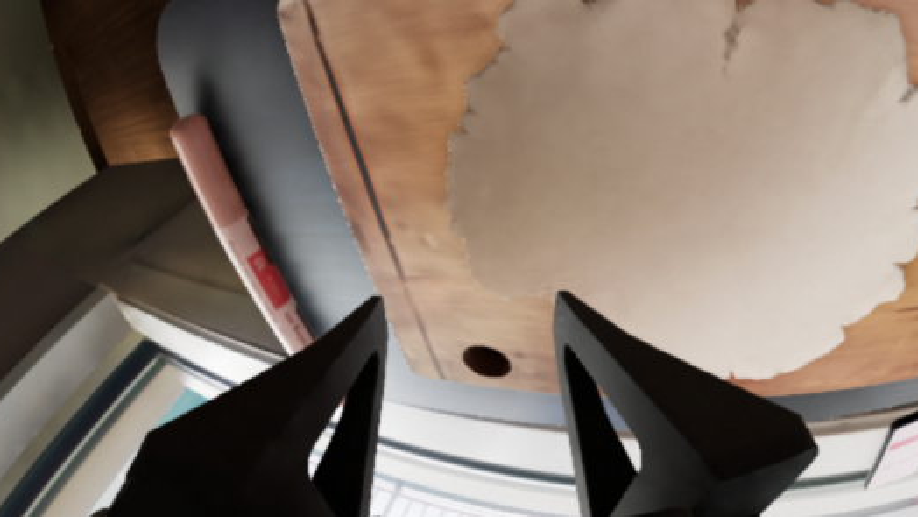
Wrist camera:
<question>What about the pale dough sheet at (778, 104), within 30 centimetres of the jaw tips?</question>
<answer>yes</answer>
<question>Are my finger tips less than 20 centimetres off from the wooden cutting board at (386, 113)?</question>
<answer>yes</answer>
<question>How far do the arm's fingertips sit from the pink rolling pin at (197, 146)? Give it in centimetres. Roughly is fine. Say it as you would aloud.</question>
<answer>twenty-three centimetres</answer>
<question>How deep is the spot at (550, 251) relative to the fingertips, in the gripper's pointing direction? Give it in centimetres. Roughly is fine. Say it as you would aloud.</question>
<answer>eight centimetres</answer>
<question>How far in the gripper's pointing direction does the spot at (402, 237) lie beyond the fingertips? Give it in centimetres. Roughly is fine. Say it as you would aloud.</question>
<answer>eleven centimetres</answer>
<question>how far is the spot at (402, 237) off the gripper centerline, left or right? Give it in centimetres. Roughly is fine. Say it as you would aloud.</question>
<answer>left by three centimetres</answer>
<question>to reach the spot at (550, 251) do the jaws go right?</question>
<answer>yes</answer>
